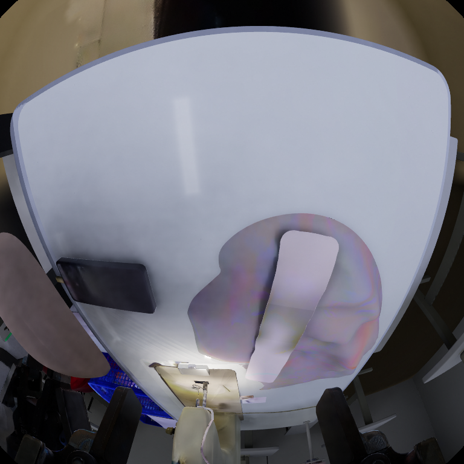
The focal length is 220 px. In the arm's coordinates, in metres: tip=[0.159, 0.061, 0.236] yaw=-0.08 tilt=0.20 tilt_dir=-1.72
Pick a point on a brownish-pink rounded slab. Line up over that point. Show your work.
Brownish-pink rounded slab: at (47, 322)
Spot straight below the gripper: (232, 233)
Error right in the image ≈ -0.145 m
Error up in the image ≈ -0.012 m
Image right, in the arm's axes = (cos(yaw), sin(yaw)) = (cos(-0.08), sin(-0.08)) = (0.997, -0.080)
Image up, in the arm's axes = (-sin(yaw), cos(yaw)) = (0.080, 0.997)
Move = error right · image right + error up · image up = -0.145 · (0.997, -0.080) + (-0.012) · (0.080, 0.997) = (-0.146, 0.000) m
New position = tip + move = (0.159, 0.061) + (-0.146, 0.000) = (0.013, 0.061) m
Distance to move = √((-0.146)² + 0.000²) = 0.146 m
Lined up before the move (within 0.02 m)? 0.146 ≥ 0.02, so no
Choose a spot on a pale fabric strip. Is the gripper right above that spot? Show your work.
Pale fabric strip: at (285, 329)
Spot straight below the gripper: (232, 233)
Error right in the image ≈ 0.065 m
Error up in the image ≈ -0.113 m
Image right, in the arm's axes = (cos(yaw), sin(yaw)) = (cos(-0.08), sin(-0.08)) = (0.997, -0.080)
Image up, in the arm's axes = (-sin(yaw), cos(yaw)) = (0.080, 0.997)
Move = error right · image right + error up · image up = 0.065 · (0.997, -0.080) + (-0.113) · (0.080, 0.997) = (0.056, -0.118) m
New position = tip + move = (0.159, 0.061) + (0.056, -0.118) = (0.215, -0.057) m
Distance to move = √(0.056² + (-0.118)²) = 0.131 m
Lined up (within 0.02 m)? 0.131 ≥ 0.02, so no
